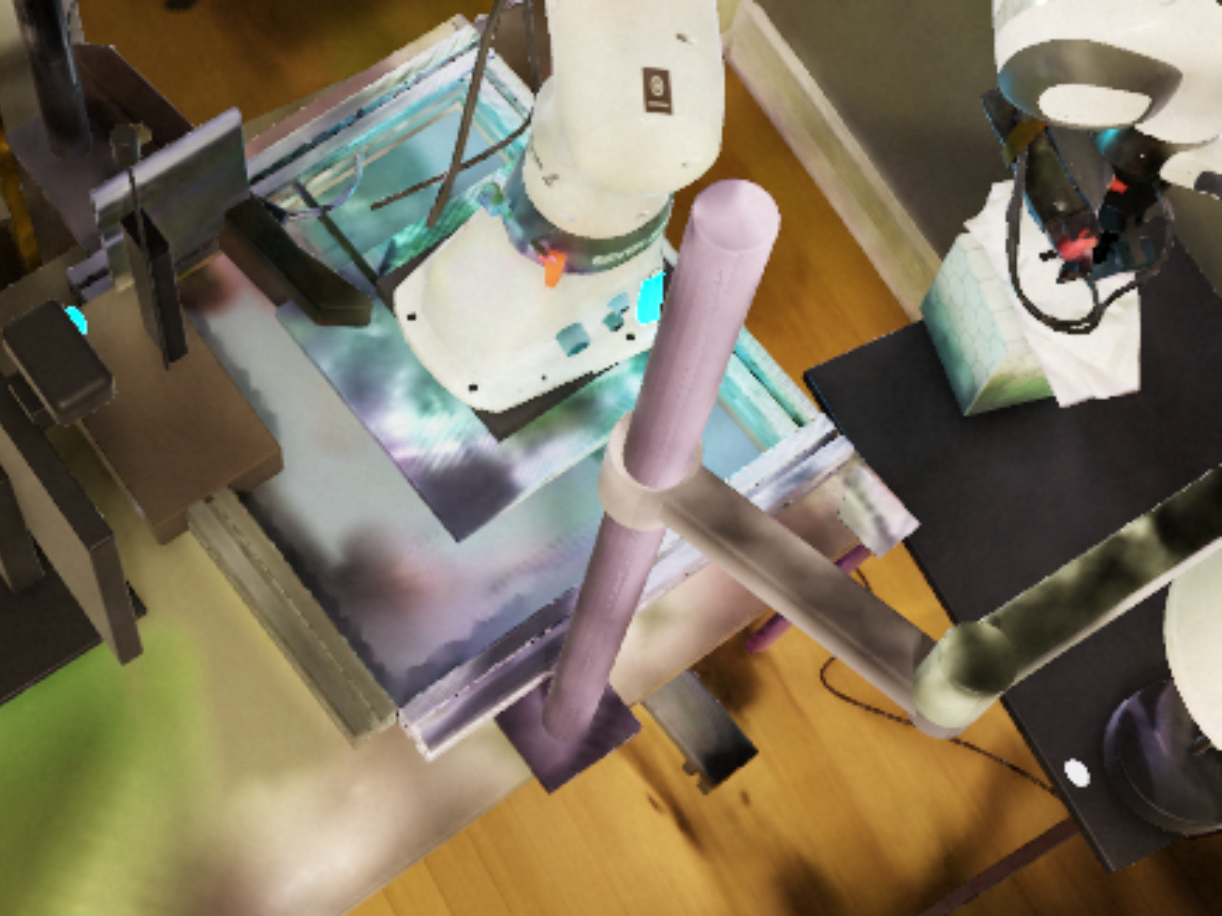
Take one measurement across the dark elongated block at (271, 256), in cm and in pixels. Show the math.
Actual size ≈ 14.0 cm
Endpoints: (224, 215), (353, 328)
Size in pixels = √((353 - 224)² + (328 - 215)²) = 171 px
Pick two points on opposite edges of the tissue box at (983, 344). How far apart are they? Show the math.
Actual size ≈ 14.3 cm
Endpoints: (946, 254), (1009, 404)
Size in pixels = √((1009 - 946)² + (404 - 254)²) = 163 px
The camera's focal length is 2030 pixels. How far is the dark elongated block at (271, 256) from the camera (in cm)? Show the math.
Distance from the camera = focal length × actual size / size in pixels = 2030 × 14.0 / 171 = 166.2 cm
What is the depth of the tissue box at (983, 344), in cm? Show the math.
Distance from the camera = focal length × actual size / size in pixels = 2030 × 14.3 / 163 = 178.1 cm
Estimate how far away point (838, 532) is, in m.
1.632
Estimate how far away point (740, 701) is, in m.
2.318
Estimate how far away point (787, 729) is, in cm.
230.5
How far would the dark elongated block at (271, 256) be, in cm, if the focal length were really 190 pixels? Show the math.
Distance from the camera = focal length × actual size / size in pixels = 190 × 14.0 / 171 = 15.6 cm
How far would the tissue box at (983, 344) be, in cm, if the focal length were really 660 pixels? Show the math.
Distance from the camera = focal length × actual size / size in pixels = 660 × 14.3 / 163 = 57.9 cm
